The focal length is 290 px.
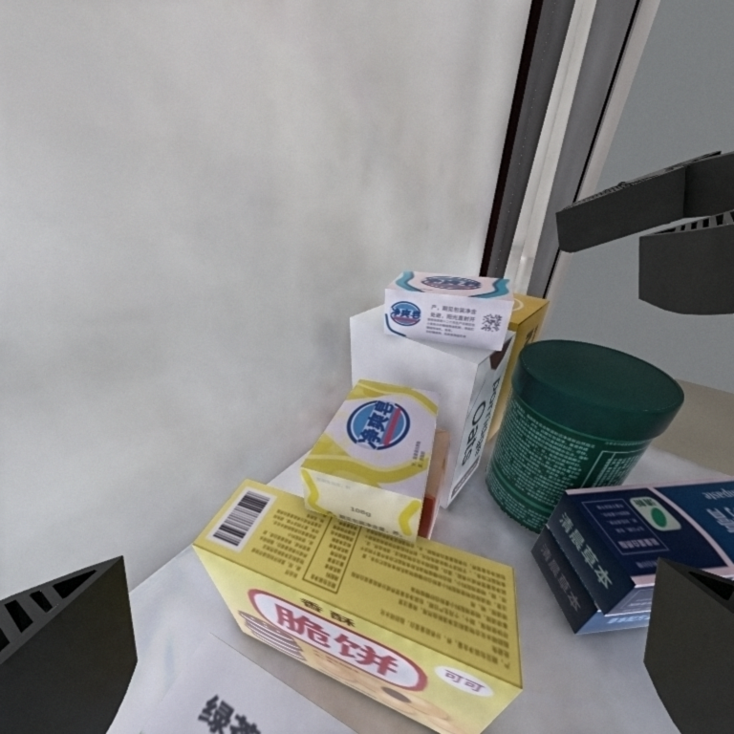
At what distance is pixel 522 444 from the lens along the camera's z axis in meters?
0.241

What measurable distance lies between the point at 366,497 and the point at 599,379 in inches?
7.52

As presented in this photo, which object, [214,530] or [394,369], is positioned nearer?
[214,530]

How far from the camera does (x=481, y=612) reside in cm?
12.3

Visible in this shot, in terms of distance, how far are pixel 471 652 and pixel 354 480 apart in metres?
0.078

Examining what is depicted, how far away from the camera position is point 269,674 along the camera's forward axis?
0.114m

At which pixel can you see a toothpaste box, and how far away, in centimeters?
(579,617), 19.9 centimeters

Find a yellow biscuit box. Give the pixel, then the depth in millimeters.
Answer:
[402,634], 117 millimeters

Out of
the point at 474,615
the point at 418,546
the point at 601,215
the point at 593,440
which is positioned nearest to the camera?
the point at 474,615

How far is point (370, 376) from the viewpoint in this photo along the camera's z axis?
28.5 cm

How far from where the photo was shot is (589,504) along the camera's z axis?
0.652 feet

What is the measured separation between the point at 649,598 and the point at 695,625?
19.1cm

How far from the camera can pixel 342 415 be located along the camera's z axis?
186 millimetres

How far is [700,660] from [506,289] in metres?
0.209

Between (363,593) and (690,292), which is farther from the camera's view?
(363,593)

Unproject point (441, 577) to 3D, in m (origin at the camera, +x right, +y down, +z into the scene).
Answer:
(0.034, 0.097, 0.134)

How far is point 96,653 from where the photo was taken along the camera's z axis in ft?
0.154

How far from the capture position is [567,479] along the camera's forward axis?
0.223 metres

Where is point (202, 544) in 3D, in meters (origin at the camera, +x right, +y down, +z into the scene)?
(-0.083, 0.089, 0.147)
